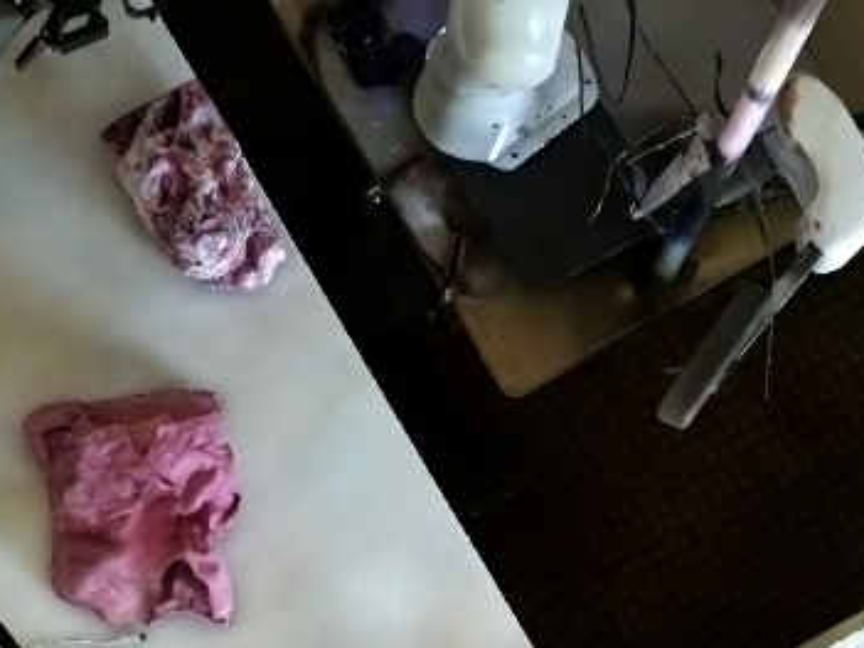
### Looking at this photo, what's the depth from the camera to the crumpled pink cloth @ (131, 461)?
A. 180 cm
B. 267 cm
B

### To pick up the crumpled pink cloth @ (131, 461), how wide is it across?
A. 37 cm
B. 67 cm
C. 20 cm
C

